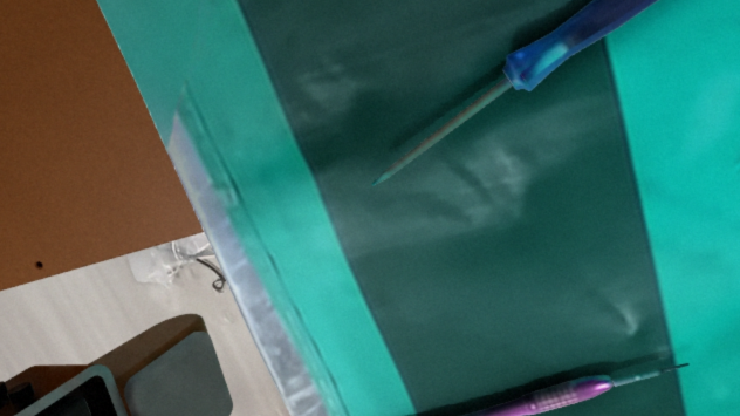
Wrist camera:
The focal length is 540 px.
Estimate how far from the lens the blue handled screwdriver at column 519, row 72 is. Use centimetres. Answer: 14.0
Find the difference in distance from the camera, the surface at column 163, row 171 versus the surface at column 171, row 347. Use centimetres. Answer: 53.9
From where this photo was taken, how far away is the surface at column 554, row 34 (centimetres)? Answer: 13.9
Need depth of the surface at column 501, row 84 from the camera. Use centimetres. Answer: 14.5
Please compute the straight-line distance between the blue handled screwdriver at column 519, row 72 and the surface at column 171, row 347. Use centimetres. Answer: 10.8
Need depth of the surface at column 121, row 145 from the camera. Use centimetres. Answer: 65.0
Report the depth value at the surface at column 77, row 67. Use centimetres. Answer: 61.5
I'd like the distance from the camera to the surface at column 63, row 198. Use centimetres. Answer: 68.8
